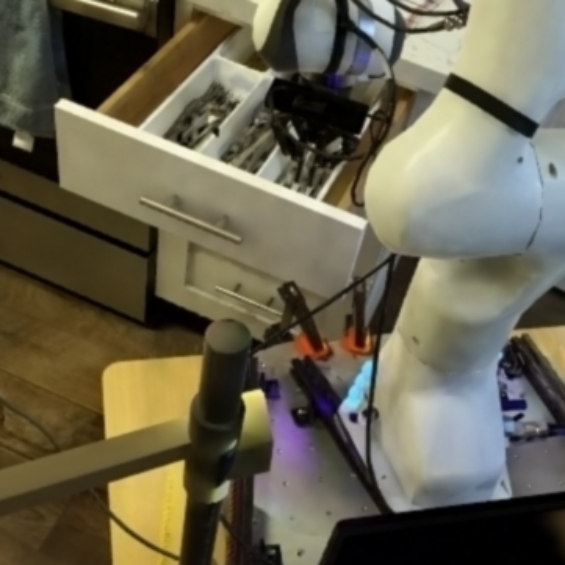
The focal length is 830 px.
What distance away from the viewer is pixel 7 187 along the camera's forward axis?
5.930ft

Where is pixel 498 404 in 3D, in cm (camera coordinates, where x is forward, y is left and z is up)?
(86.7, -22.7, -12.8)

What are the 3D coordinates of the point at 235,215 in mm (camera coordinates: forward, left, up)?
(1133, 63, 92)

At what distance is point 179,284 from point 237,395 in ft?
4.431

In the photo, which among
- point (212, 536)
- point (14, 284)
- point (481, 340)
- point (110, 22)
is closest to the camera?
point (212, 536)

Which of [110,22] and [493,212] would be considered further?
[110,22]

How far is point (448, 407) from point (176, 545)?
0.314 metres

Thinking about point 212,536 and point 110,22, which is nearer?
point 212,536

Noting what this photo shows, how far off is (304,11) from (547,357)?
553mm

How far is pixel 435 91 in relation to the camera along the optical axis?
123.6 centimetres

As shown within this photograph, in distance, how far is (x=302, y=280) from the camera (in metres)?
1.167

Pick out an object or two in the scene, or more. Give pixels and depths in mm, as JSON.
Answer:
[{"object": "gray towel", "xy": [16, 30], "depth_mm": 1389}]

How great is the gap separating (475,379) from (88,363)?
1.224m

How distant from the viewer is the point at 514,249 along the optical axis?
27.08 inches

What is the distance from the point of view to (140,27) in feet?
4.378

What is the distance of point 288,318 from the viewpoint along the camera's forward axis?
109.6 cm

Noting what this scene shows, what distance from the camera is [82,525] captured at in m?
1.640

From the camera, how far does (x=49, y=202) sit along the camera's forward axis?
1.786 metres
